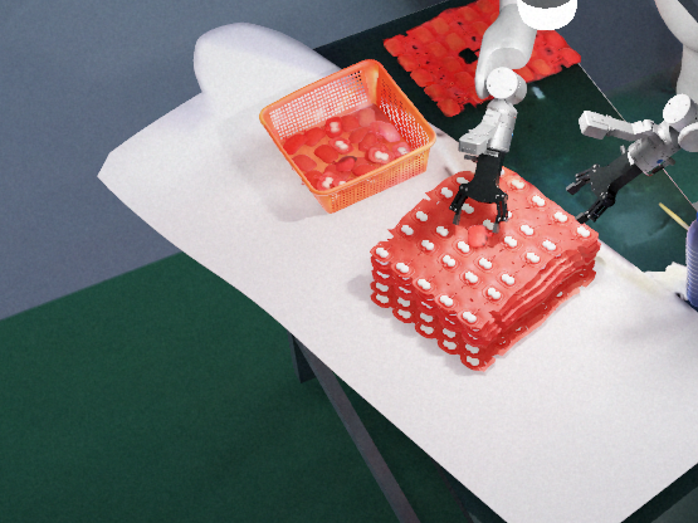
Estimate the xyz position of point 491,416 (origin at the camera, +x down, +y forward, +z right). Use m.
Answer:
(0.276, 3.956, 0.252)

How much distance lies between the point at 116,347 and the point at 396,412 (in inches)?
56.25

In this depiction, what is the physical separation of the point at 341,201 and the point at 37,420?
115.7 cm

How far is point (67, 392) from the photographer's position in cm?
518.1

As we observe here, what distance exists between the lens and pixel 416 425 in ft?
12.990

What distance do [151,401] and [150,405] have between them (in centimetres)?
1.1

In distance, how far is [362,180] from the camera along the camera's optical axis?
4.284 meters

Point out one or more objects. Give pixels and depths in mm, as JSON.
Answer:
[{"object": "white sheet", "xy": [245, 62], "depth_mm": 4648}, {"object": "orange basket", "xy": [372, 91], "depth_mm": 4522}, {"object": "red sheet", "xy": [439, 76], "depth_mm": 4617}]

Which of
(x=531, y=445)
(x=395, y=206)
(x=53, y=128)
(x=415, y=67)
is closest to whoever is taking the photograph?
(x=531, y=445)

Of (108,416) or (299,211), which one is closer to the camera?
(299,211)

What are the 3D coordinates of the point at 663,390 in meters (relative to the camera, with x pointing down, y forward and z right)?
(0.229, 3.957, 0.559)

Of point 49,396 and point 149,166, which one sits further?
point 49,396

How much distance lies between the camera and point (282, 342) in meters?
5.220

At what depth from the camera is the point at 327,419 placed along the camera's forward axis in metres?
5.046

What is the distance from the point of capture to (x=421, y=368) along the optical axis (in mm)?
4049

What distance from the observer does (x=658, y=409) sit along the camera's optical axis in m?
3.929

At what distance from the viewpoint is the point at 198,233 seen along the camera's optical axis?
4348 mm

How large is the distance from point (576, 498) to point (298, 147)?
103.5cm
